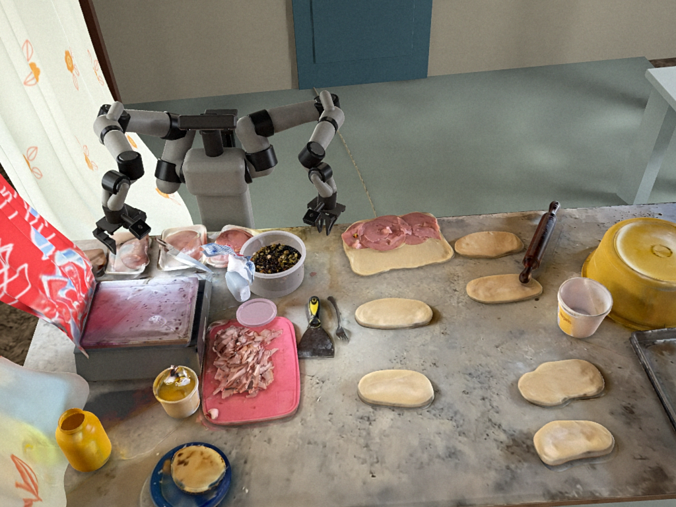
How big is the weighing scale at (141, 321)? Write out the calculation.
True size ≈ 29.5 cm
Edges: (86, 315), (194, 310)
Size in the image = √((194 - 86)² + (315 - 310)²) = 108 px
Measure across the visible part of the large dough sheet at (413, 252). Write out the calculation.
True size ≈ 33.2 cm
Edges: (348, 259), (452, 248)
Size in the image = √((452 - 348)² + (259 - 248)²) = 105 px
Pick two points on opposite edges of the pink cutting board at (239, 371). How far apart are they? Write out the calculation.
True size ≈ 26.0 cm
Edges: (202, 373), (298, 368)
Size in the image = √((298 - 202)² + (373 - 368)²) = 96 px
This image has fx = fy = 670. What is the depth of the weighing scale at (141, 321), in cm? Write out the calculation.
Depth = focal length · true size / size in the image = 670 · 29.5 / 108 = 183.0 cm
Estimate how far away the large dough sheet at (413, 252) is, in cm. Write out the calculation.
Depth = focal length · true size / size in the image = 670 · 33.2 / 105 = 211.8 cm
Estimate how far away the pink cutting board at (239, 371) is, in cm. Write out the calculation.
Depth = focal length · true size / size in the image = 670 · 26.0 / 96 = 181.5 cm
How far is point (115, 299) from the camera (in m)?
1.884
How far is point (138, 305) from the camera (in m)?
1.864
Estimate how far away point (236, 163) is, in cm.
211.5
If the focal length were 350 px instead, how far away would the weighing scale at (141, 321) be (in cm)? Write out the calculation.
Depth = focal length · true size / size in the image = 350 · 29.5 / 108 = 95.6 cm
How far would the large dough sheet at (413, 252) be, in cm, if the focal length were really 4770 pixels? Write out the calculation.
Depth = focal length · true size / size in the image = 4770 · 33.2 / 105 = 1508.2 cm
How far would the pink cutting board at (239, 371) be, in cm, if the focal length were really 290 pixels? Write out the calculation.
Depth = focal length · true size / size in the image = 290 · 26.0 / 96 = 78.5 cm
